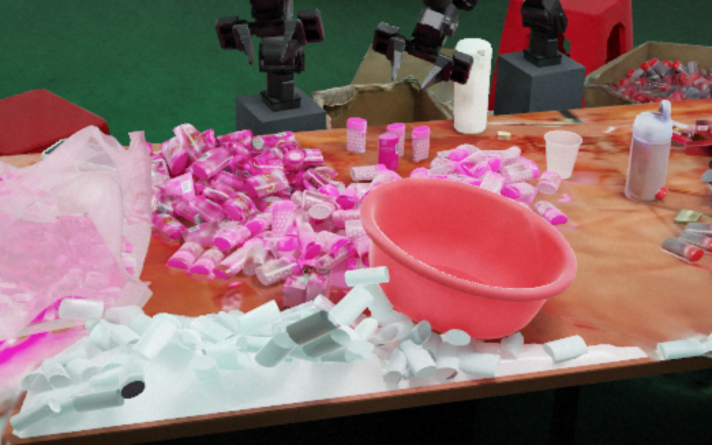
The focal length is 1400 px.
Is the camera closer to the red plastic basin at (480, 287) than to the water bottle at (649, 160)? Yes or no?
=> Yes
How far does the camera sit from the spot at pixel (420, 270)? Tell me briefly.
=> I'd say 1.94 m.
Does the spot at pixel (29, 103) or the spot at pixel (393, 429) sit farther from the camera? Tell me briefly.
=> Probably the spot at pixel (29, 103).
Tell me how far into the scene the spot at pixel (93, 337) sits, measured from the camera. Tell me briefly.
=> I'd estimate 1.97 m.
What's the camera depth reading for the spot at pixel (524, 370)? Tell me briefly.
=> Close to 2.00 m.
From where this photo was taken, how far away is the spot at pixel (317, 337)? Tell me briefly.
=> Roughly 1.81 m from the viewpoint.
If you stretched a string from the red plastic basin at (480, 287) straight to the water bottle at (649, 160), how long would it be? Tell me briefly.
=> Roughly 0.65 m in a straight line.
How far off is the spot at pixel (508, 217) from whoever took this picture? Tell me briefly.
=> Roughly 2.21 m from the viewpoint.
